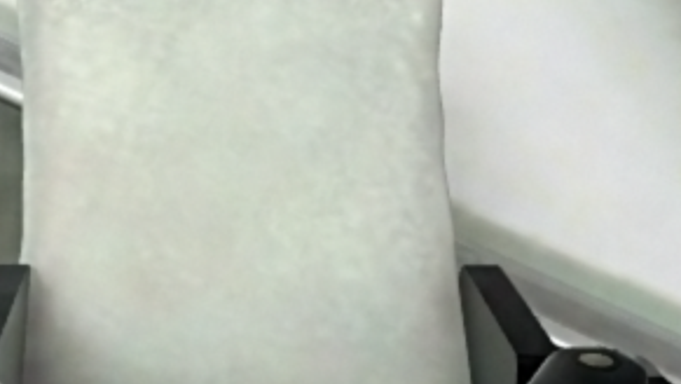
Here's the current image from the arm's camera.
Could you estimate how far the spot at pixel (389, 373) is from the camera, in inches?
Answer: 7.5
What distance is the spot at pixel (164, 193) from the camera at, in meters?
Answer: 0.201
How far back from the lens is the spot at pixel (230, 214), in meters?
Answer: 0.200
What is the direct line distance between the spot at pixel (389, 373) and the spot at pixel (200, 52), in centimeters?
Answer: 6.4
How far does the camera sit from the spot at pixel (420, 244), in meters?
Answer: 0.201
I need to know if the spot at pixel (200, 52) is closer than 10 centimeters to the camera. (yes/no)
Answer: no
